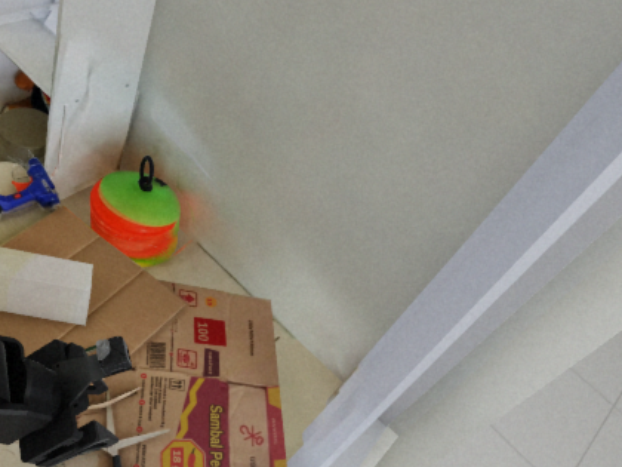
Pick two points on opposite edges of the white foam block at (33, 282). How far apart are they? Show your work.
Actual span: about 8.9 cm
Edge pixels: (28, 315), (38, 255)
Apparent span = sqrt((38 - 28)^2 + (315 - 255)^2) = 61 px
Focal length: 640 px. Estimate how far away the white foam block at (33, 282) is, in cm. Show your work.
Depth = focal length * actual span / apparent span = 640 * 8.9 / 61 = 93.4 cm
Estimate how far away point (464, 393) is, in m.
1.080
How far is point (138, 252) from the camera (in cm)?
126.7
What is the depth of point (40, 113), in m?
1.362
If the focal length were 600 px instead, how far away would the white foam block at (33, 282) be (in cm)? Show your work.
Depth = focal length * actual span / apparent span = 600 * 8.9 / 61 = 87.5 cm
